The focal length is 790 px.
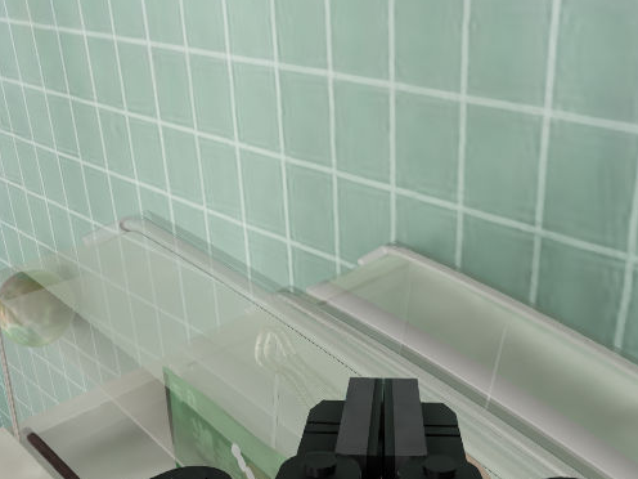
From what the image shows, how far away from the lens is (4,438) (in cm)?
24.0

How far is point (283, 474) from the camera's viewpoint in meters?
0.113

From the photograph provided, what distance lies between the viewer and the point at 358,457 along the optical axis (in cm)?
12.1

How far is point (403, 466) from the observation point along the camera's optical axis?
0.114 meters

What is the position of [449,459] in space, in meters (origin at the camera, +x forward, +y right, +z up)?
(0.113, 0.019, -0.032)

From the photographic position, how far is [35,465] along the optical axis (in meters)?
0.229

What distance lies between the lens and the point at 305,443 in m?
0.134

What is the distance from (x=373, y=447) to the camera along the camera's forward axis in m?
0.123

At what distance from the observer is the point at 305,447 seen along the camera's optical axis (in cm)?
13.2

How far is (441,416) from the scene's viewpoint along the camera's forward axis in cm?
14.4
